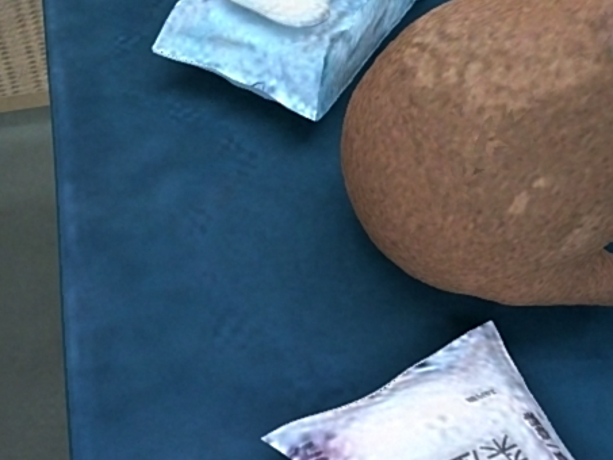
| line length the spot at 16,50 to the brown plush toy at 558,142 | 49.0 inches |
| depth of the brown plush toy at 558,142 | 11.3 inches |
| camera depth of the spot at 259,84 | 17.1 inches |
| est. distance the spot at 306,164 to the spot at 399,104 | 4.9 inches |
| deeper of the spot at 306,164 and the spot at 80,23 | the spot at 80,23 |
